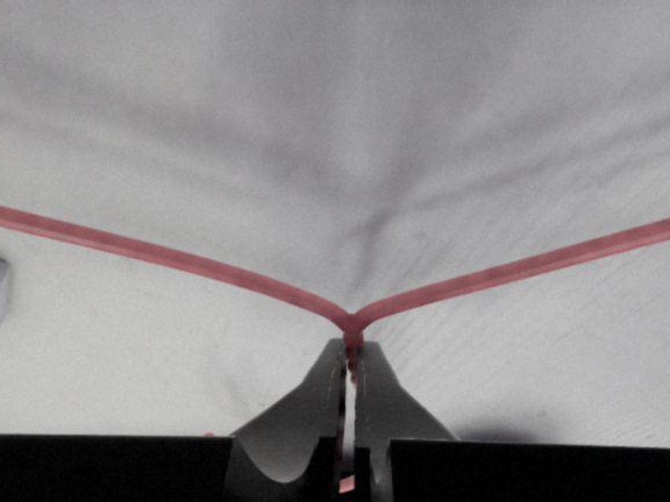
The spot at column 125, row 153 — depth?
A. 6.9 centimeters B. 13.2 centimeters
B
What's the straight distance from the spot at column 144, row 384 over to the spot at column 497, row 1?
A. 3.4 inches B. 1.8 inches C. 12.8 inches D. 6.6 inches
D
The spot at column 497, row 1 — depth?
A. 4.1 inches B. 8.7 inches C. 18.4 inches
A
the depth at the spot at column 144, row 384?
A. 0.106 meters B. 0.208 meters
B
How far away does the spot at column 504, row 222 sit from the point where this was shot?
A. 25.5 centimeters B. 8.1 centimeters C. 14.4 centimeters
C
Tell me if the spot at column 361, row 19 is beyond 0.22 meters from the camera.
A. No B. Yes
A
